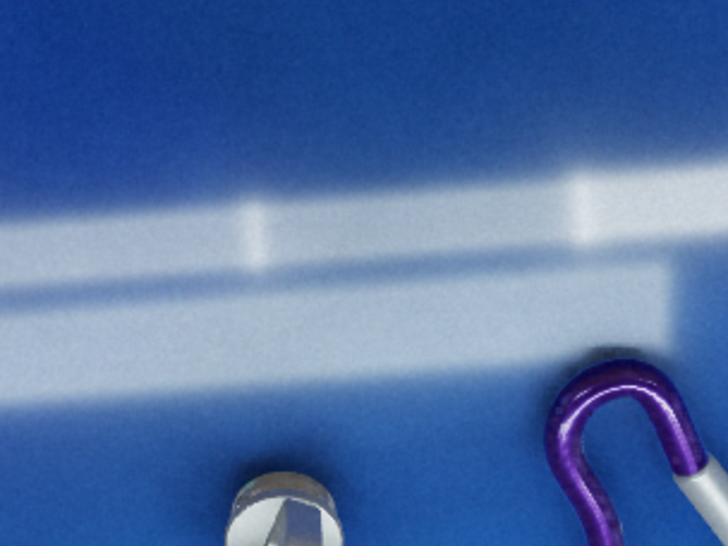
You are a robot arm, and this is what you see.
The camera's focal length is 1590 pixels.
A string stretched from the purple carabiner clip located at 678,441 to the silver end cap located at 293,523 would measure 3.6 centimetres.
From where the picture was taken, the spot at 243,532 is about 14.7 centimetres away.
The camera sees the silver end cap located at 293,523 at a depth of 14.1 centimetres.
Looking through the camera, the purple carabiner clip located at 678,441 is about 14.6 centimetres away.
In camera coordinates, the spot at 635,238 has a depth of 14.2 centimetres.
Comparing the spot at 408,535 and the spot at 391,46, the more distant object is the spot at 408,535.
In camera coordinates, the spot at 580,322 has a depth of 14.5 centimetres.
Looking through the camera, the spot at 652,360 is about 14.7 centimetres away.
